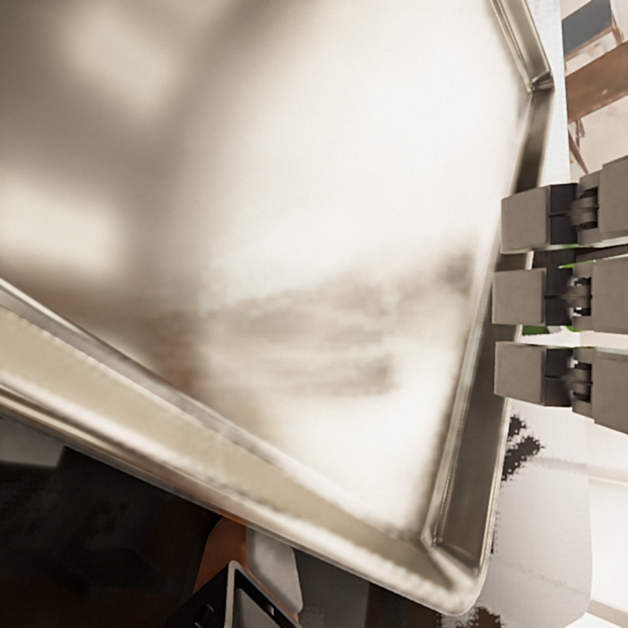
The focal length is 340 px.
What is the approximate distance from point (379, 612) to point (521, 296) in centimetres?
17.0

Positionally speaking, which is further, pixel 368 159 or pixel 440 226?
pixel 440 226

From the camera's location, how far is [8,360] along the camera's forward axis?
7.4 cm

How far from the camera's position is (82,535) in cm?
9.7

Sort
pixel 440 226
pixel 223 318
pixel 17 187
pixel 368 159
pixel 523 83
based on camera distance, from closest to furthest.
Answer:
pixel 17 187
pixel 223 318
pixel 368 159
pixel 440 226
pixel 523 83

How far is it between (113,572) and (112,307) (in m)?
0.078

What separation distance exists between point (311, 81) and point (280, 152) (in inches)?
2.06

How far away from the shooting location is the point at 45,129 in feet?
0.334

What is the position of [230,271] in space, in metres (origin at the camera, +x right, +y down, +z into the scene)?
(-0.033, -0.017, 0.135)

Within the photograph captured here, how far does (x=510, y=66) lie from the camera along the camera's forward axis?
0.405 metres

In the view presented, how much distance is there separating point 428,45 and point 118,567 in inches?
14.41

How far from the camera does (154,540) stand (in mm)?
108

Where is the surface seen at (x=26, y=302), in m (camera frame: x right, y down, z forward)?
(-0.078, -0.003, 0.093)

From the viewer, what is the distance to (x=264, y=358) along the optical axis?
0.459 feet

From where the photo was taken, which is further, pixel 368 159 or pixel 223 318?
pixel 368 159

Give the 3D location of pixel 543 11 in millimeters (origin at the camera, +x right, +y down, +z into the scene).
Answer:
(376, -495, 564)

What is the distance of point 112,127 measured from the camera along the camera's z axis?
114mm

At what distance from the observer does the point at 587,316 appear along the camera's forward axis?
16.0 cm

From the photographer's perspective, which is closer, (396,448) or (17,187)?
(17,187)

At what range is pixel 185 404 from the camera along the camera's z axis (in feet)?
0.382

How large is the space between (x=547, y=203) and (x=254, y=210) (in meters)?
0.136

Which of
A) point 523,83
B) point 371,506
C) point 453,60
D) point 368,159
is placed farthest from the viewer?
point 523,83

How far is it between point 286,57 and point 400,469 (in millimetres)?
219
